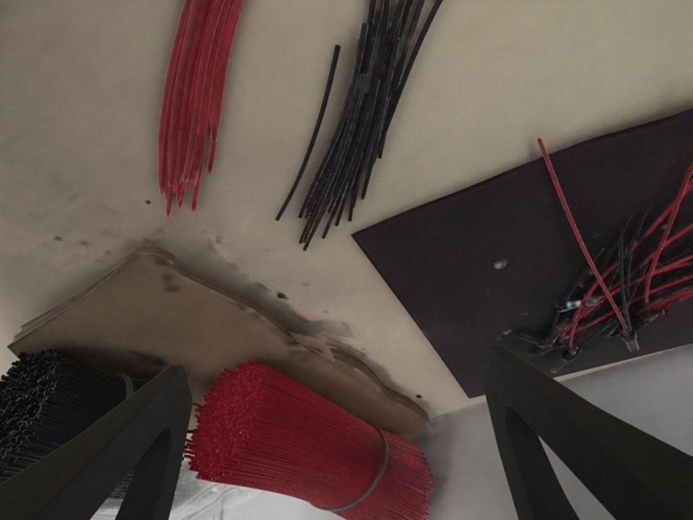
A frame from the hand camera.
more remote of the black wires at (365, 158) and the red wires at (204, 61) - the black wires
the spot at (166, 97) depth - 4 inches
depth at the spot at (622, 166) - 5 inches
the red wires at (204, 61)–the black wires at (365, 158) distance - 2 inches
further back: the spot at (488, 21) or the spot at (277, 244) - the spot at (277, 244)
the spot at (462, 244) range from camera - 6 inches
range delta the spot at (270, 389) minus the spot at (645, 164) - 2 inches
